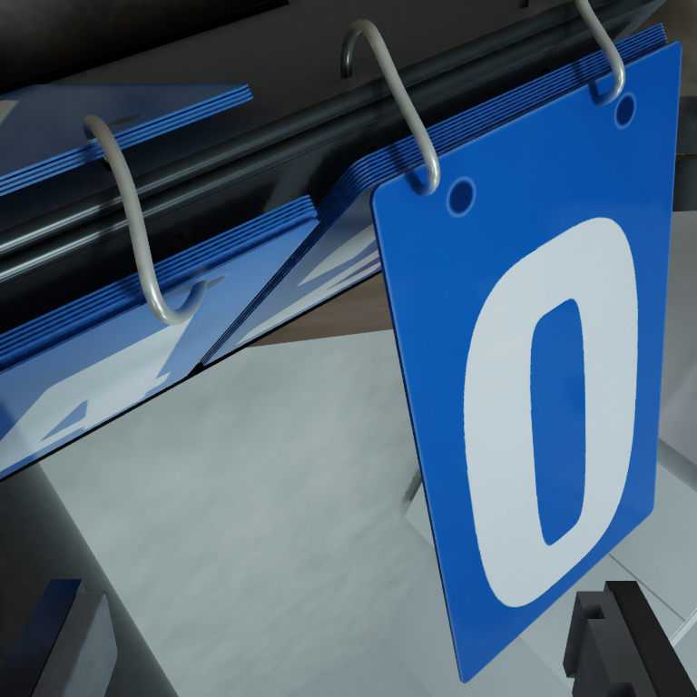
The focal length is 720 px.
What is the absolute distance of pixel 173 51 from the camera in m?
0.216

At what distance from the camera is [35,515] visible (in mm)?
299

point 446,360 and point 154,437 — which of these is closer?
point 446,360

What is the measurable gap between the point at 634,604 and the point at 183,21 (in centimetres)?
22.9

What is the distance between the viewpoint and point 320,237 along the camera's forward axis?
0.130 meters

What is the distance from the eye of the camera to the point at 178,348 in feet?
0.518

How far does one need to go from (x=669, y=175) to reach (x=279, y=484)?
1.853m

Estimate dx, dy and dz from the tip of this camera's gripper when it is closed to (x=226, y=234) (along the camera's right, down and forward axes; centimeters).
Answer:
(-1.7, -4.9, 1.6)

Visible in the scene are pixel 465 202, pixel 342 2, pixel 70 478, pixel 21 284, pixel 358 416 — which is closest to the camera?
pixel 21 284

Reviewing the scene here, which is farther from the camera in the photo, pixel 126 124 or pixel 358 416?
pixel 358 416

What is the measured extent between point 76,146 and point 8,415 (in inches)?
1.89

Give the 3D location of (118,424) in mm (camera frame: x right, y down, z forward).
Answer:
(-452, 149, 1419)

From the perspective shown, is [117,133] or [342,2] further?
[342,2]

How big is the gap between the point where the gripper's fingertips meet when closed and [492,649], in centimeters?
11.9

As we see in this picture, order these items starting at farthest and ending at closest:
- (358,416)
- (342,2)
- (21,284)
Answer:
(358,416) > (342,2) > (21,284)

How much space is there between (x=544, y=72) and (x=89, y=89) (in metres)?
0.097

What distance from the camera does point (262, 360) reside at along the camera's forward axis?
1.594 metres

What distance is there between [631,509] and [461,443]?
3.53 inches

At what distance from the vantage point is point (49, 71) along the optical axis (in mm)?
221

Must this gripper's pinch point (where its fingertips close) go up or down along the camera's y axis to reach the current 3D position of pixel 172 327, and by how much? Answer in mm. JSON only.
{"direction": "up", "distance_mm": 36}

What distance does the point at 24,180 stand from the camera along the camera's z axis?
9.2 centimetres

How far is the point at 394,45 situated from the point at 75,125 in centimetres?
6.3

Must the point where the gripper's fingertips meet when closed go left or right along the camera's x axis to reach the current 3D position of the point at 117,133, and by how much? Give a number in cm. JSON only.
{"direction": "left", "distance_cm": 3.1}

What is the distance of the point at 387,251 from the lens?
4.62 inches

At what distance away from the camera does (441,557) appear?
0.159m

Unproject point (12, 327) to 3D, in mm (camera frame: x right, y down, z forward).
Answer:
(-50, -3, 106)

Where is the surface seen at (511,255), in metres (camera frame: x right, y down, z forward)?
(0.031, -0.018, 0.136)
